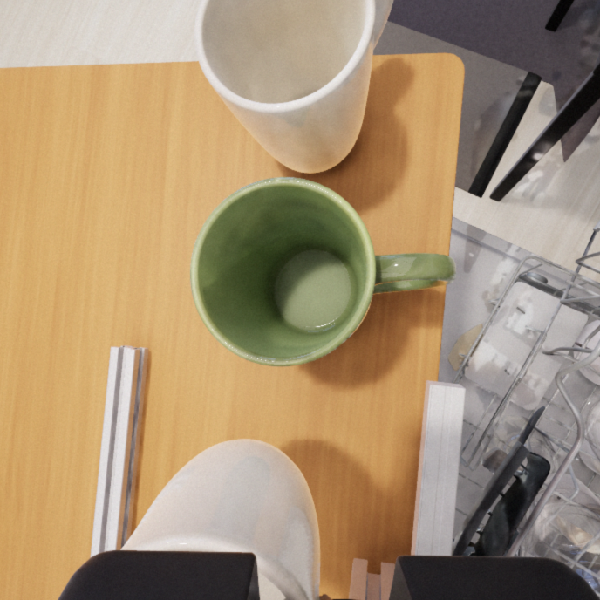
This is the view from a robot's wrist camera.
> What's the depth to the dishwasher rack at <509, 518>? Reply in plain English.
The dishwasher rack at <509, 518> appears at a camera distance of 338 mm.
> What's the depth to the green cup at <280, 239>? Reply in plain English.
The green cup at <280, 239> appears at a camera distance of 260 mm.
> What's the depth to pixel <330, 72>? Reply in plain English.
Pixel <330, 72> appears at a camera distance of 268 mm.
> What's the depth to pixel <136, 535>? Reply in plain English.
Pixel <136, 535> appears at a camera distance of 124 mm.
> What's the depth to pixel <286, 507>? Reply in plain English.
Pixel <286, 507> appears at a camera distance of 143 mm.
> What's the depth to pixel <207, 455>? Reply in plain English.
Pixel <207, 455> appears at a camera distance of 169 mm.
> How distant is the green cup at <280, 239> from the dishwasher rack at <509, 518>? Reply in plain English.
distance from the dishwasher rack at <509, 518> to the green cup at <280, 239> is roughly 295 mm
